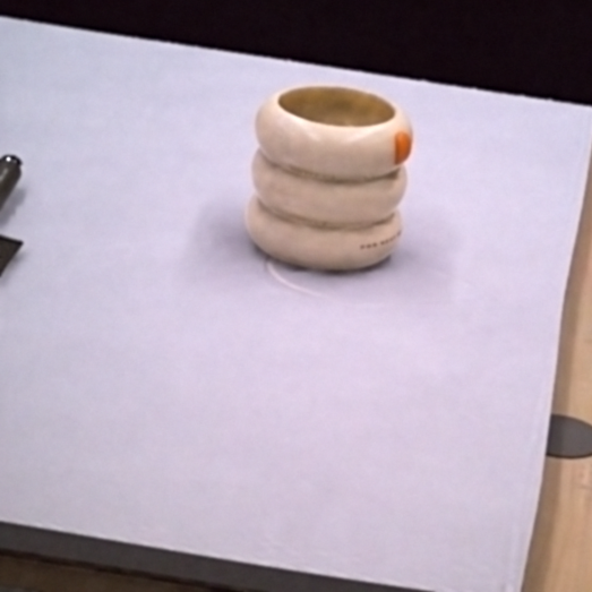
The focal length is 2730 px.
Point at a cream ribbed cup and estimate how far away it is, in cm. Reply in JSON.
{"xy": [336, 170], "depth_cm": 173.8}
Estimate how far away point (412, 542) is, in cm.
144.5
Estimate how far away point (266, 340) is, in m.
1.664
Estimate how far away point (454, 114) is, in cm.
208.1
